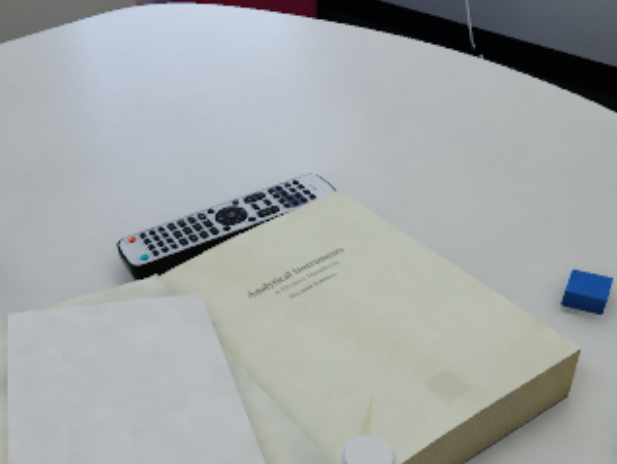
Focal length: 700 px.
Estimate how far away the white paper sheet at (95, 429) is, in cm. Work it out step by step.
True size ≈ 13.8 cm
Endpoints: (8, 446), (242, 401)
Size in pixels = √((242 − 8)² + (446 − 401)²) = 238 px
Distance = focal length × true size / size in pixels = 700 × 13.8 / 238 = 40.6 cm
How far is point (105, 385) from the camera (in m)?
0.436
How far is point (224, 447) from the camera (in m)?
0.398
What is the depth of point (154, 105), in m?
0.875
